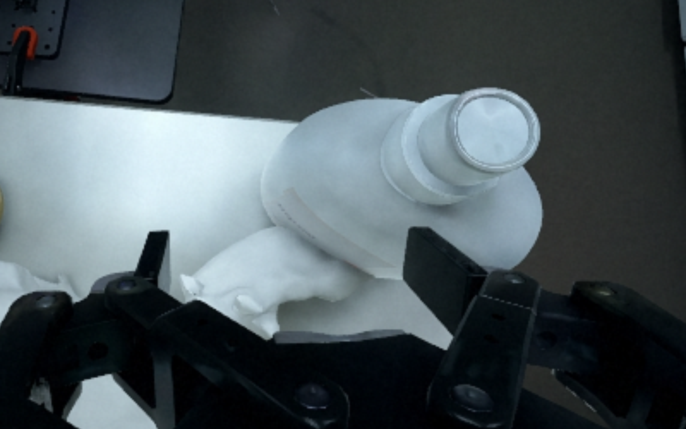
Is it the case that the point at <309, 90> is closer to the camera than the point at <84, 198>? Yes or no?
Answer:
No.
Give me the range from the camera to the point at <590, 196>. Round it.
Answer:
69 inches.
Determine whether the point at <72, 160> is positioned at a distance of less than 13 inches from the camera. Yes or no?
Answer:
No.
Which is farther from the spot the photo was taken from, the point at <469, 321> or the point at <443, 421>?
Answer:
The point at <469, 321>.
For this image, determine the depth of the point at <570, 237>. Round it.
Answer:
67 inches.
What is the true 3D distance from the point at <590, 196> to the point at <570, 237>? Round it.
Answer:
7 inches.
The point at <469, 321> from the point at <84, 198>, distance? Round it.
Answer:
18 inches.
